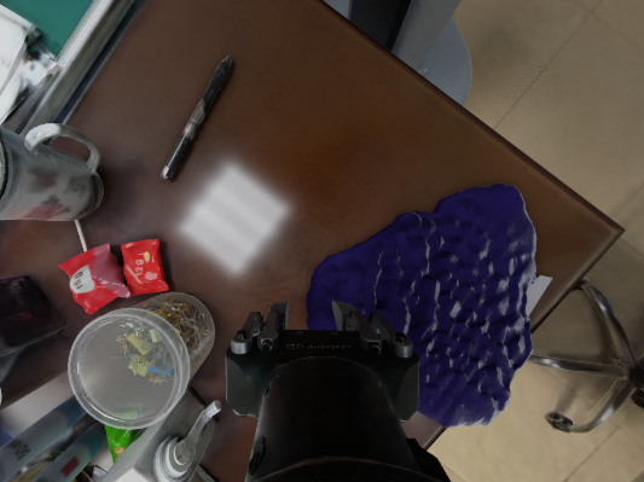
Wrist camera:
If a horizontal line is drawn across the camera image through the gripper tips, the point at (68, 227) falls above it.
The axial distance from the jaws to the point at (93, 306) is 0.6 cm.
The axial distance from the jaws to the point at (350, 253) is 2.0 cm.
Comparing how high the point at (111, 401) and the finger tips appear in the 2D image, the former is lower.
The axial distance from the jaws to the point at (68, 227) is 2.7 cm.
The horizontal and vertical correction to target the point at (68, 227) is 27.8 cm to the left and 7.4 cm up.
